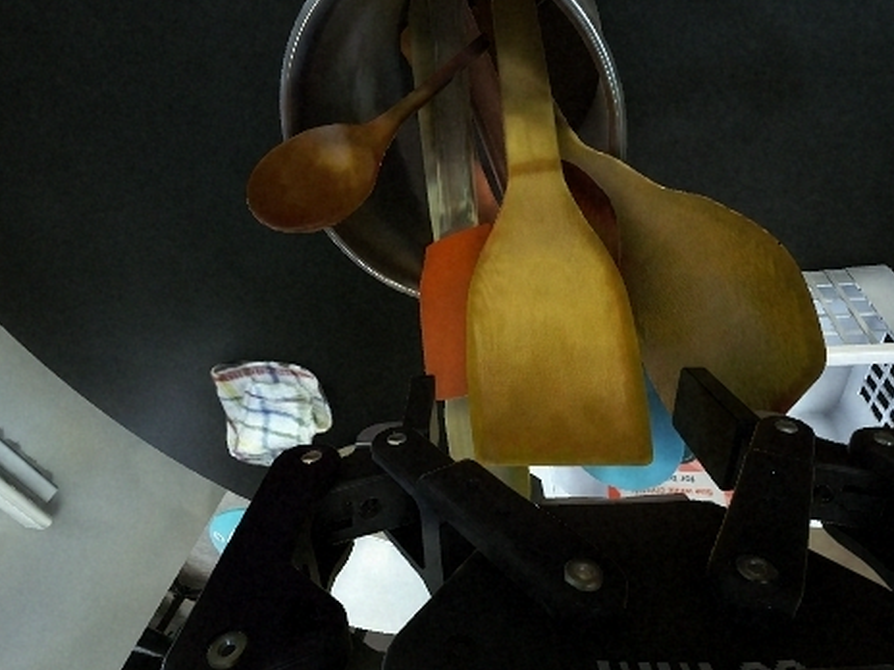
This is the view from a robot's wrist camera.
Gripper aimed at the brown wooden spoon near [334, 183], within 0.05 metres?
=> nope
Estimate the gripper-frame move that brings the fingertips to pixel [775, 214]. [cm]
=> right: 19 centimetres, up: 3 centimetres, forward: 22 centimetres
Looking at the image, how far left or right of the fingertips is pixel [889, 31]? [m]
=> right: 0.21 metres
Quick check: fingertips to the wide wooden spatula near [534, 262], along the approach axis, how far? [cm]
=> approx. 3 centimetres
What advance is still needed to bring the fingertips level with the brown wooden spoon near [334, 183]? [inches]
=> approx. 3 inches
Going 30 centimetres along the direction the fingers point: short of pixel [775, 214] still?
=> nope
